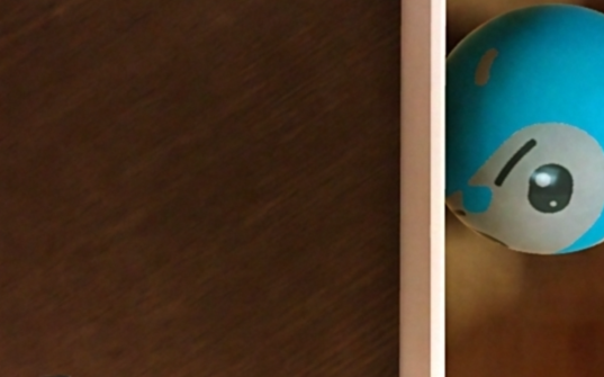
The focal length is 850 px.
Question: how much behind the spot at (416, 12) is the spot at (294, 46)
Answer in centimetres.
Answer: Around 7.0 cm.

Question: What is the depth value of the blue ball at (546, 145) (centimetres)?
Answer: Around 17.5 cm.

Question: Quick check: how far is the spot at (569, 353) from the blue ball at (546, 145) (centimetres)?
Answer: Around 8.1 cm.

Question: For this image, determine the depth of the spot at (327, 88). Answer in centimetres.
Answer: Around 23.7 cm.

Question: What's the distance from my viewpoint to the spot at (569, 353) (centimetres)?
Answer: Around 23.0 cm.

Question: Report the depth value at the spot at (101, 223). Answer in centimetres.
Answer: Around 23.9 cm.

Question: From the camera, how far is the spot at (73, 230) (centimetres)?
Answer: Around 23.9 cm.

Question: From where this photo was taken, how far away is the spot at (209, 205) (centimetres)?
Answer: Around 23.8 cm.

